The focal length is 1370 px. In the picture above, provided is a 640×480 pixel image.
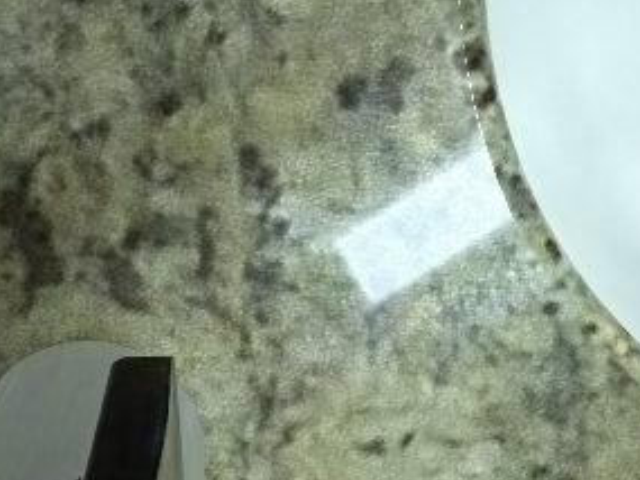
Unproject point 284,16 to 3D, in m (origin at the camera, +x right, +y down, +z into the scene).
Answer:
(-0.009, -0.057, 0.353)

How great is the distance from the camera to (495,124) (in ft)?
1.191

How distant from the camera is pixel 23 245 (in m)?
0.358

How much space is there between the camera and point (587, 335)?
373 millimetres

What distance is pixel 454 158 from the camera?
363 mm

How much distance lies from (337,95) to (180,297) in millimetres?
68

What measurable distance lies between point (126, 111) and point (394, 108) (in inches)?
2.73

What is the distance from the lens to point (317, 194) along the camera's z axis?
36.2 centimetres

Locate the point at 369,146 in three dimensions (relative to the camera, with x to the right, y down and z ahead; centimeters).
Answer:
(1.3, -2.4, 36.0)

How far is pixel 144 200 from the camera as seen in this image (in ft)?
1.177

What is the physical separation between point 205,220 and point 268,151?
2.5cm

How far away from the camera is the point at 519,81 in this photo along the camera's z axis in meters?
0.433

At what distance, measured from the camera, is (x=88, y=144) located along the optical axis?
35.5cm

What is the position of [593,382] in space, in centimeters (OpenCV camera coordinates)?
(7.6, 3.9, 37.5)

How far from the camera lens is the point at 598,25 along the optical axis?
46.8 cm

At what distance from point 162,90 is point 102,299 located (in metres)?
0.057
